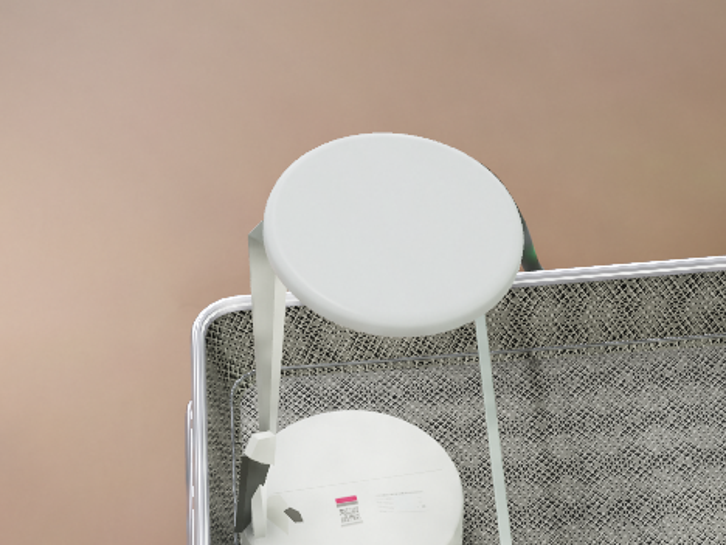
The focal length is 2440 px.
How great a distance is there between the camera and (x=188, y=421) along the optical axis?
1.315 m

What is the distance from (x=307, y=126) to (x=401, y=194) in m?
0.563

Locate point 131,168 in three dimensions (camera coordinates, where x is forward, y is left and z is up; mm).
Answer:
(1618, 154, 69)

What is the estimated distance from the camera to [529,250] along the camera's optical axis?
1.309 meters

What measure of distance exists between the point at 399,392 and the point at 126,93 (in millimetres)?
443

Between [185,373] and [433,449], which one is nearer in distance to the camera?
[433,449]

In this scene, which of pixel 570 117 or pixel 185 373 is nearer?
pixel 185 373

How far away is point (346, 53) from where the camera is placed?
169.1 cm

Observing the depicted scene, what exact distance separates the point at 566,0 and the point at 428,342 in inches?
18.94

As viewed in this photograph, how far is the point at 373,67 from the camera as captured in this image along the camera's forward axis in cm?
168.0

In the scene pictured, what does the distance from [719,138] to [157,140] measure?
375mm

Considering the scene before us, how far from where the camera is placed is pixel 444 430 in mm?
1290

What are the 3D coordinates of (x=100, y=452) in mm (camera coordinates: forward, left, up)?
(1453, 156, -107)

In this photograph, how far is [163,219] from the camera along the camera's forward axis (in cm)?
158.5

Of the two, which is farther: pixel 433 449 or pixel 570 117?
pixel 570 117

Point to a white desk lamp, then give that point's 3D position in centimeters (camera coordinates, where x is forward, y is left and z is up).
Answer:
(373,247), at (106.2, -0.4, 1.1)

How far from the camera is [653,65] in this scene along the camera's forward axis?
5.491 feet

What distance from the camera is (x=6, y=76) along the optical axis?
168.4 cm
